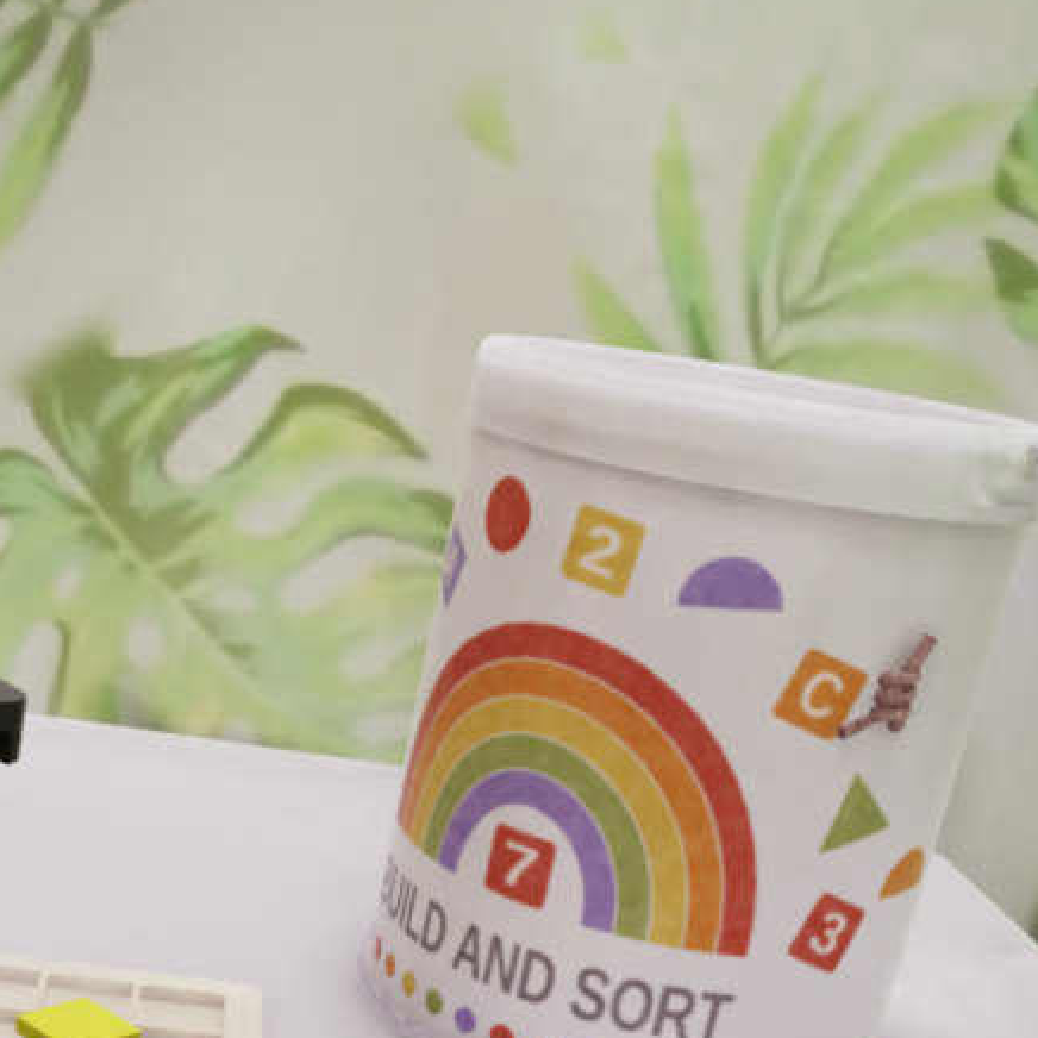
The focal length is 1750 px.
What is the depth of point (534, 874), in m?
0.517
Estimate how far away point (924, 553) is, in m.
0.478
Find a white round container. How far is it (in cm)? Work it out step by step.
Position in the image: (774, 793)
Edges: (409, 736), (933, 848)
Apparent size = √((933 − 409)² + (848 − 736)²) = 536 px
Physical size ≈ 16.2 cm
Depth = focal length × physical size / apparent size = 1750 × 16.2 / 536 = 52.9 cm
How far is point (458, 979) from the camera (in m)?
0.541
